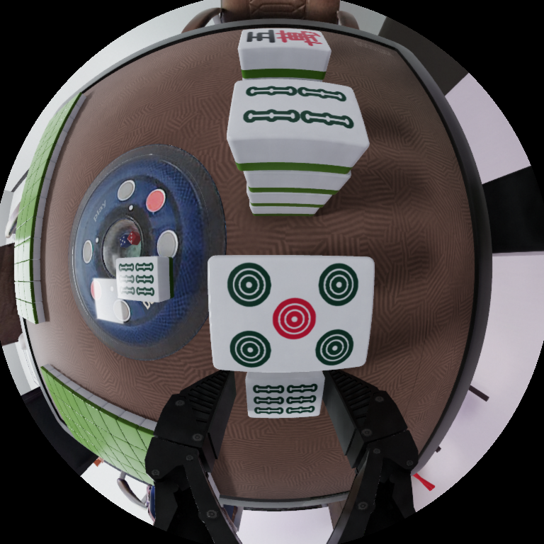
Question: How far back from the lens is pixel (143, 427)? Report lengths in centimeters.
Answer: 14.1 cm

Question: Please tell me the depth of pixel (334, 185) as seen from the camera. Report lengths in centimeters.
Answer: 8.6 cm

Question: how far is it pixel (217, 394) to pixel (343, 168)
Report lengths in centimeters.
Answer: 13.0 cm

